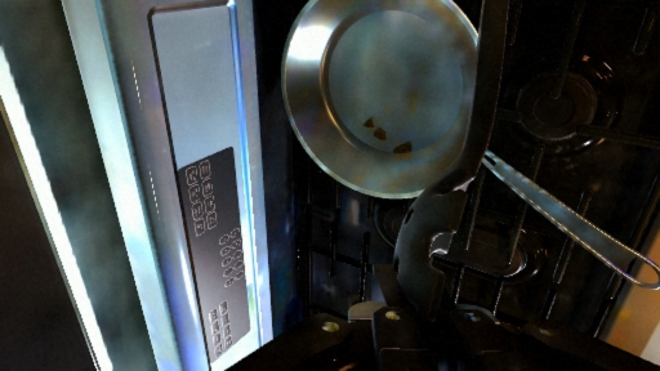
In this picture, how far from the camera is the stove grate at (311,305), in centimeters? Around 82.5 cm.
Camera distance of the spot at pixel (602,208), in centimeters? About 53.2 cm from the camera.
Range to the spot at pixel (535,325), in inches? Roughly 4.6 in from the viewpoint.
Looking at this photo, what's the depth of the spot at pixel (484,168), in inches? It's about 21.3 in away.
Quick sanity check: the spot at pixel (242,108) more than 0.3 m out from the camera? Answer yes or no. Yes
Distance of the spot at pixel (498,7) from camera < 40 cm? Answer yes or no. Yes
